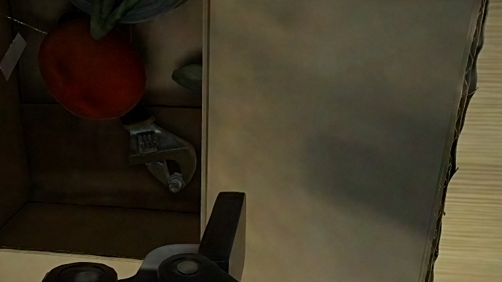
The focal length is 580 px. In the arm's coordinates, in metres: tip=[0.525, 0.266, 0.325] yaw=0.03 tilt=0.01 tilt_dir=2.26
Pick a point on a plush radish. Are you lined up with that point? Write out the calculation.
Plush radish: pixel (106, 57)
Going straight down, the gripper lands at: (337, 37)
Error right in the picture ≈ -0.164 m
Error up in the picture ≈ -0.006 m
Picture right, in the arm's axes = (cos(yaw), sin(yaw)) = (cos(0.03), sin(0.03)) = (1.000, 0.030)
Picture up, in the arm's axes = (-sin(yaw), cos(yaw)) = (-0.030, 1.000)
Move = error right × picture right + error up × picture up = -0.164 × (1.000, 0.030) + (-0.006) × (-0.030, 1.000) = (-0.164, -0.011) m
New position = tip + move = (0.525, 0.266) + (-0.164, -0.011) = (0.361, 0.255) m
Distance to move = √((-0.164)² + (-0.011)²) = 0.164 m
Lined up (within 0.02 m)? 0.164 ≥ 0.02, so no
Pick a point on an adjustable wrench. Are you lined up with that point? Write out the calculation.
Adjustable wrench: pixel (154, 163)
Going straight down, the gripper lands at: (337, 37)
Error right in the picture ≈ -0.149 m
Error up in the picture ≈ -0.108 m
Picture right, in the arm's axes = (cos(yaw), sin(yaw)) = (cos(0.03), sin(0.03)) = (1.000, 0.030)
Picture up, in the arm's axes = (-sin(yaw), cos(yaw)) = (-0.030, 1.000)
Move = error right × picture right + error up × picture up = -0.149 × (1.000, 0.030) + (-0.108) × (-0.030, 1.000) = (-0.146, -0.112) m
New position = tip + move = (0.525, 0.266) + (-0.146, -0.112) = (0.379, 0.154) m
Distance to move = √((-0.146)² + (-0.112)²) = 0.184 m
Lined up (within 0.02 m)? 0.184 ≥ 0.02, so no
